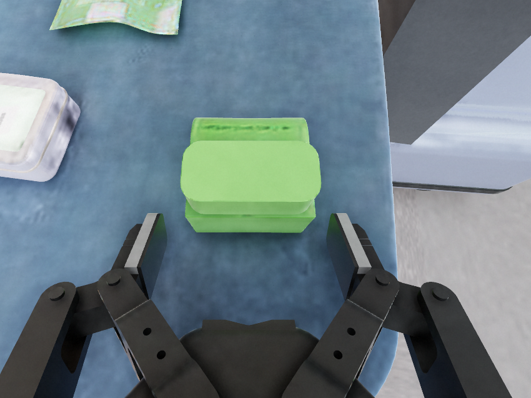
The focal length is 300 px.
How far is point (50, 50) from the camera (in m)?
0.23
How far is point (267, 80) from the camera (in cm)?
22.1
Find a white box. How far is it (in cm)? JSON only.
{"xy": [11, 111], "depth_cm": 17.7}
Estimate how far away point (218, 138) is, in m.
0.16
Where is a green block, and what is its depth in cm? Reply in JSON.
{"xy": [243, 184], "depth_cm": 12.9}
